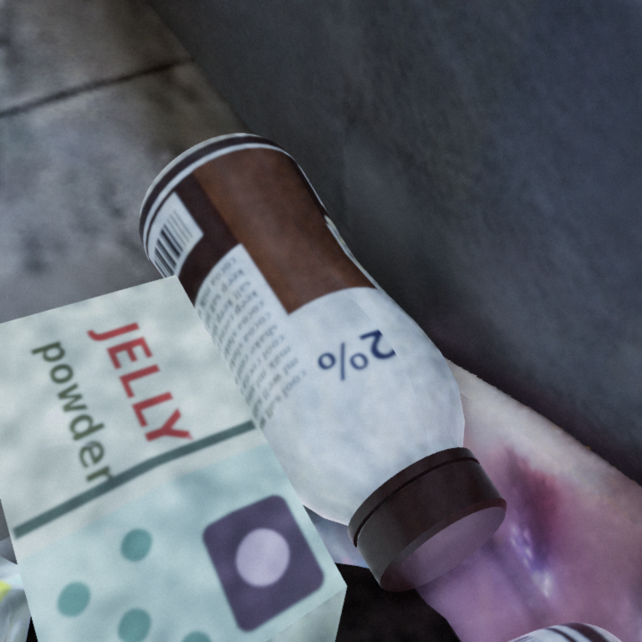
| depth reading for the point at (460, 64) | 23.3cm |
| distance between the point at (287, 422) and the point at (630, 370) | 8.3cm |
| measured depth of the point at (242, 289) | 25.4cm |
| camera-to-point at (287, 422) distance | 23.4cm |
| the point at (122, 370) distance from lens | 24.0cm |
| depth to the point at (143, 532) | 21.2cm |
